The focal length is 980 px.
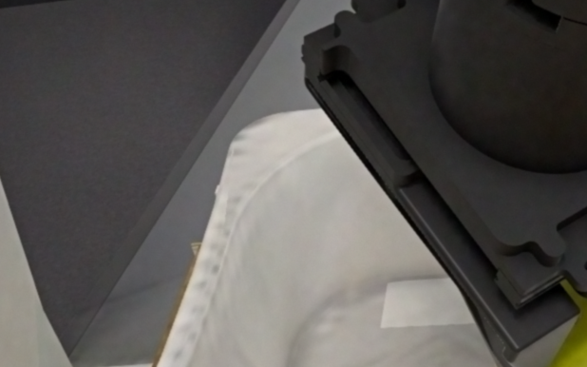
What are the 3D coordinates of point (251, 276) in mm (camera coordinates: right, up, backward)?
(-20, -44, -471)

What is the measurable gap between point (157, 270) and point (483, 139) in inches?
28.45

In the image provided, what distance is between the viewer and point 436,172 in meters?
0.231

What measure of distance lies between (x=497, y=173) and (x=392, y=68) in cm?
3.8

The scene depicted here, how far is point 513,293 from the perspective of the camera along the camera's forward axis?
0.223m

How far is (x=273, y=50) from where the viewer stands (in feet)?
3.972

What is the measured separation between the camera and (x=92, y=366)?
2.757ft

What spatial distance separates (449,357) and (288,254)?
0.097 metres

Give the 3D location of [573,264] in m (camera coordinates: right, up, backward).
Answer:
(0.064, -0.019, -0.221)

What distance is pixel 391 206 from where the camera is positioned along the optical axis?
0.519 metres

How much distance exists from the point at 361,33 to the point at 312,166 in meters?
0.255

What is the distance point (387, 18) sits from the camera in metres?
0.249

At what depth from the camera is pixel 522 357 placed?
23.9 cm

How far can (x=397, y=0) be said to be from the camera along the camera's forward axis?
25.7 centimetres

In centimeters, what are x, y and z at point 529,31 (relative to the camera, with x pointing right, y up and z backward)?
(4.6, 3.0, -18.9)

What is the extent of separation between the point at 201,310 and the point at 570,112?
9.53 inches

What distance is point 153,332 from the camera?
0.856 metres
